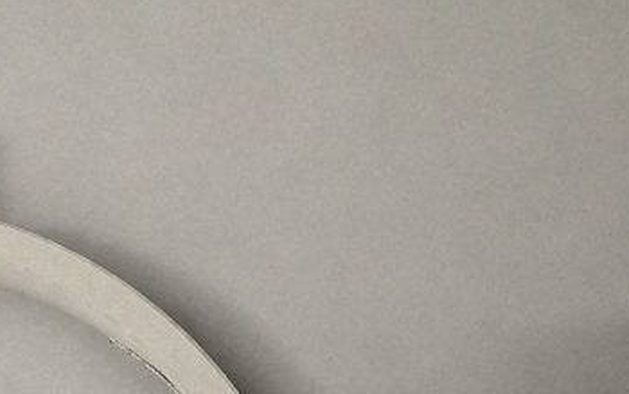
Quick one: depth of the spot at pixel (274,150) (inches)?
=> 6.2 inches
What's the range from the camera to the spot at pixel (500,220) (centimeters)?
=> 15.7 centimeters
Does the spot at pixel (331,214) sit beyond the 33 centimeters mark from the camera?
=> no
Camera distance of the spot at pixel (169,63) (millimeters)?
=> 162 millimeters
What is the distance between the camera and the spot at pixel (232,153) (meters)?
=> 0.158 meters
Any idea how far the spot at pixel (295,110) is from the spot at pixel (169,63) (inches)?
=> 0.8 inches
